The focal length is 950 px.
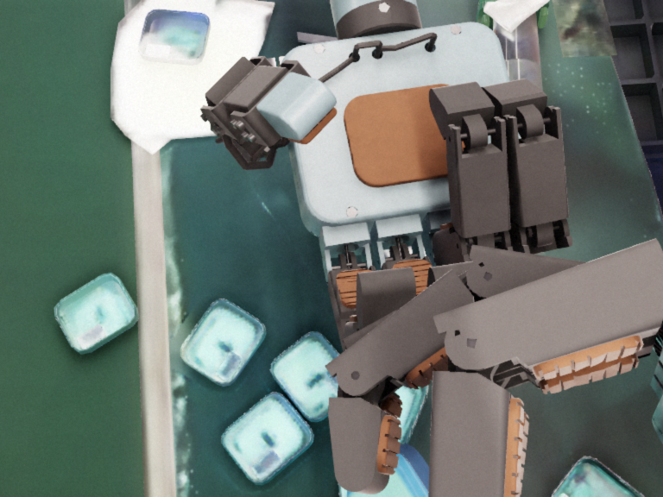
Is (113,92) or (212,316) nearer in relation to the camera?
(212,316)

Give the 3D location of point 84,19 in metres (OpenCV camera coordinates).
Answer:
(-0.171, -0.159, 0.653)

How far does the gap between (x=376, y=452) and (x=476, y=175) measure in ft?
0.497

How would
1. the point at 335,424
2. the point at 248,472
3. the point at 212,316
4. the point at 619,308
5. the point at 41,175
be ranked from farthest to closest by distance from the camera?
the point at 41,175 > the point at 212,316 > the point at 248,472 > the point at 335,424 > the point at 619,308

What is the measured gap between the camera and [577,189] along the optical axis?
582 mm

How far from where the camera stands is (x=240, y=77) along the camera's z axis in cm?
40.7

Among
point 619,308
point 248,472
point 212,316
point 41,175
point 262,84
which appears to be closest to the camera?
point 619,308

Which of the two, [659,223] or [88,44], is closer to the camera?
[659,223]

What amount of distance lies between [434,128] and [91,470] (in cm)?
28.1

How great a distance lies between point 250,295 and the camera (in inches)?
22.49

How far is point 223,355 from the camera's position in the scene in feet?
1.828

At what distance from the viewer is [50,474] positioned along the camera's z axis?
54.2 centimetres

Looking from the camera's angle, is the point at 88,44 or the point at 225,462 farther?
the point at 88,44

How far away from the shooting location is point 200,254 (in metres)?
0.583

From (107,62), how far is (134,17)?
0.119ft

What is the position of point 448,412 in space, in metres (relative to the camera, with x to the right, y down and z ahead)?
(0.026, 0.036, 0.208)

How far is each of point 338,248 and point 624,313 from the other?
0.248 m

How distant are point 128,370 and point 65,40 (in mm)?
240

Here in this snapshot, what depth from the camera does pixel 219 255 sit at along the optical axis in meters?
0.582

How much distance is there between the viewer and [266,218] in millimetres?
589

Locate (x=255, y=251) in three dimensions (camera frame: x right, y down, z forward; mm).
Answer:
(-46, 2, 581)

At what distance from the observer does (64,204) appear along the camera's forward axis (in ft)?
1.980

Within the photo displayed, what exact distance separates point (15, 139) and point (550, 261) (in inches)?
17.97
